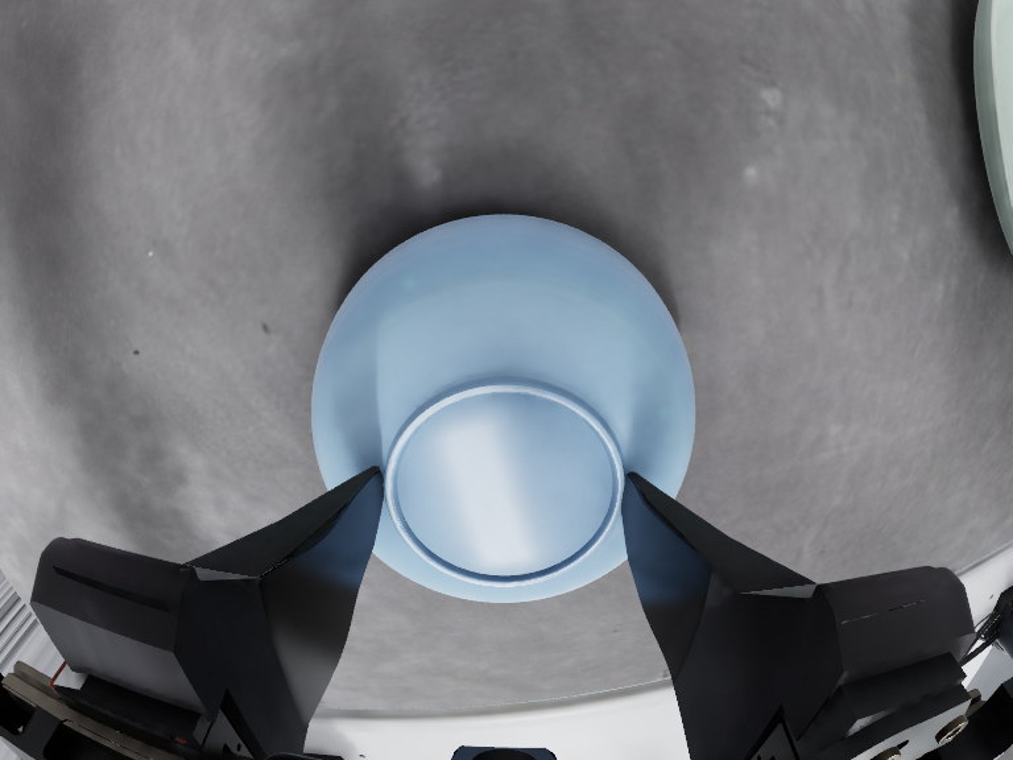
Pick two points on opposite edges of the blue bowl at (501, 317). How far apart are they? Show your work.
Actual size ≈ 11.5 cm
Edge pixels: (503, 213), (503, 602)
Size in the image = 602 - 213 = 389 px
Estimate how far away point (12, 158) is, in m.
0.141
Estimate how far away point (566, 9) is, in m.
0.133
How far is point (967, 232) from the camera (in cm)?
15.3
